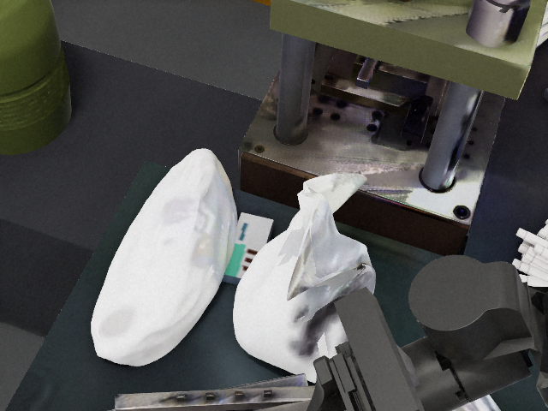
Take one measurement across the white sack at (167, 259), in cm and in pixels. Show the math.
True span ≈ 13.4 cm
Edges: (124, 237), (219, 287)
Span in the image = sqrt((219 - 124)^2 + (287 - 237)^2) = 107 px
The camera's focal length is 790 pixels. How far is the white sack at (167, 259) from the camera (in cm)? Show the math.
Depth = focal length * true span / span in the image = 790 * 13.4 / 107 = 98.9 cm
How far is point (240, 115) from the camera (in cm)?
160.7
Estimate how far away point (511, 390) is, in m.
0.92
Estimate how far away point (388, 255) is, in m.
1.02
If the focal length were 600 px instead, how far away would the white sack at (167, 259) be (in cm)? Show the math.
Depth = focal length * true span / span in the image = 600 * 13.4 / 107 = 75.1 cm
